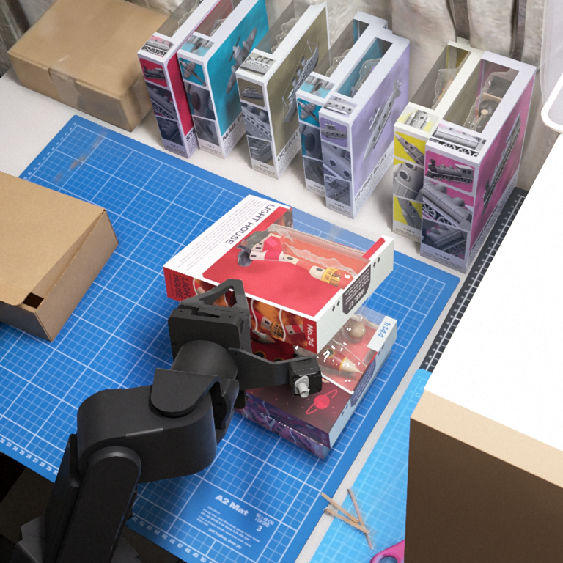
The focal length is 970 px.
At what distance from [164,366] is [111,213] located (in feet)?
0.810

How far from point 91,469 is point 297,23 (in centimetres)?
64.6

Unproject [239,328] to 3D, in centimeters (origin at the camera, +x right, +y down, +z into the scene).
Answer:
(-3.7, 4.1, 84.9)

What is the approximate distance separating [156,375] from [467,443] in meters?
0.447

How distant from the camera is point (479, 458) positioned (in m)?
0.413

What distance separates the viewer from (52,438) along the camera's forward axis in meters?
1.110

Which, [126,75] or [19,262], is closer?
[19,262]

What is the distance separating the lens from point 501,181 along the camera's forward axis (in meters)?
1.150

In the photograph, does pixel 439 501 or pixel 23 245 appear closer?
pixel 439 501

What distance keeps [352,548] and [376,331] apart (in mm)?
229

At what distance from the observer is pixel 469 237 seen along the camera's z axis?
1.117m

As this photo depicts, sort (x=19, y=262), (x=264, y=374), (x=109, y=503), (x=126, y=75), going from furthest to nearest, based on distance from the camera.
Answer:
(x=126, y=75)
(x=19, y=262)
(x=264, y=374)
(x=109, y=503)

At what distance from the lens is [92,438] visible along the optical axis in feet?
2.549

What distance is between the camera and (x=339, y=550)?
100.8 cm

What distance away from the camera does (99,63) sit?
133.6 centimetres

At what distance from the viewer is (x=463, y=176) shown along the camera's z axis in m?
1.036

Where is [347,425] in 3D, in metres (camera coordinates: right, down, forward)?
(0.073, 0.160, 1.085)
